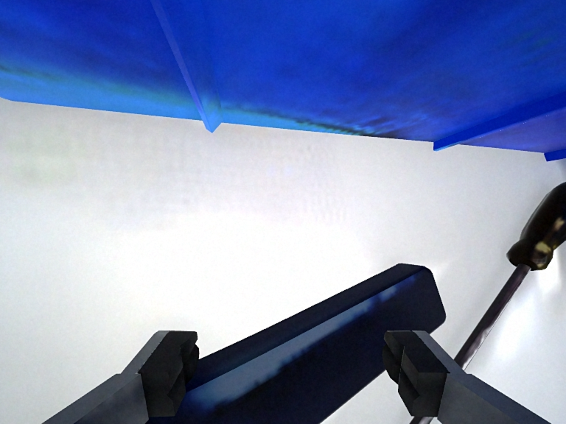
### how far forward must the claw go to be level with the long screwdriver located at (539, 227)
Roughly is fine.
8 centimetres

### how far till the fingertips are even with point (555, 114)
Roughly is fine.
5 centimetres

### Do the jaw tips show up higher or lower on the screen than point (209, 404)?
higher

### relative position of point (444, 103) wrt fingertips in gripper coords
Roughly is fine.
right 7 centimetres, up 10 centimetres and forward 3 centimetres

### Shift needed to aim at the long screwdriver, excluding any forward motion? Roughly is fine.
right 21 centimetres and up 3 centimetres

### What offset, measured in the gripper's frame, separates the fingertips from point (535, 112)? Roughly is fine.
right 12 centimetres, up 10 centimetres and forward 3 centimetres

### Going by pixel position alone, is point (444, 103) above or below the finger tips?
above

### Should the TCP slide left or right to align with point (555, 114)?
right

